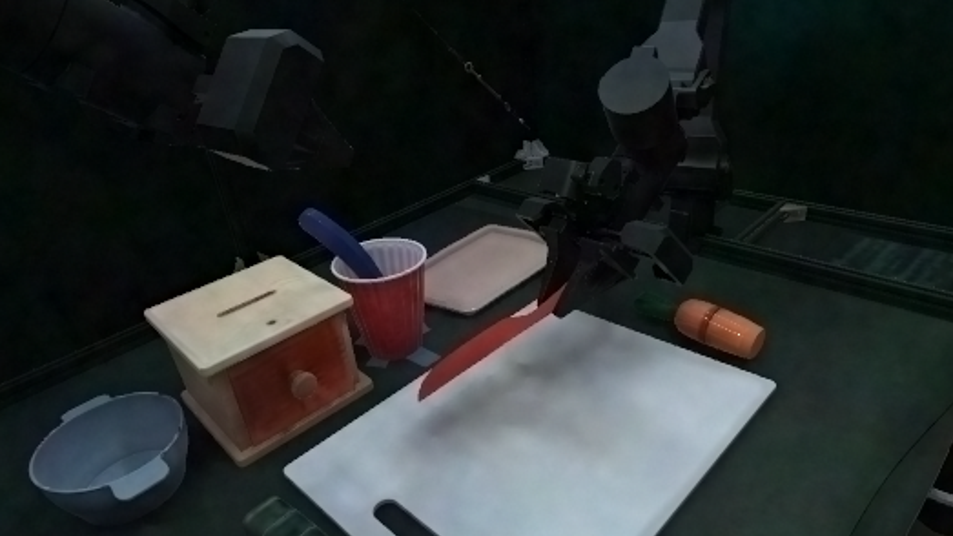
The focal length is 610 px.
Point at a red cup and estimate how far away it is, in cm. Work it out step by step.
Position in the image: (398, 299)
Edge pixels: (379, 239), (379, 359)
Size in pixels = 359 − 239 = 120 px
Physical size ≈ 13.4 cm
Distance from the camera = focal length × physical size ÷ size in pixels = 610 × 13.4 ÷ 120 = 68.1 cm
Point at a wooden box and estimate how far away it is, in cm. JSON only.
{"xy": [250, 381], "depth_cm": 53.2}
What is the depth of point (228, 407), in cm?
53.1
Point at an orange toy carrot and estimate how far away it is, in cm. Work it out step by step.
Position in the image: (735, 341)
Edge pixels: (642, 293), (761, 347)
Size in pixels = √((761 − 642)² + (347 − 293)²) = 131 px
Physical size ≈ 14.2 cm
Distance from the camera = focal length × physical size ÷ size in pixels = 610 × 14.2 ÷ 131 = 66.1 cm
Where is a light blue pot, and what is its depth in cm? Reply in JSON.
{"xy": [88, 454], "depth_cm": 55.3}
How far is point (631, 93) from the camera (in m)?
0.495
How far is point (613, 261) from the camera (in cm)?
53.9
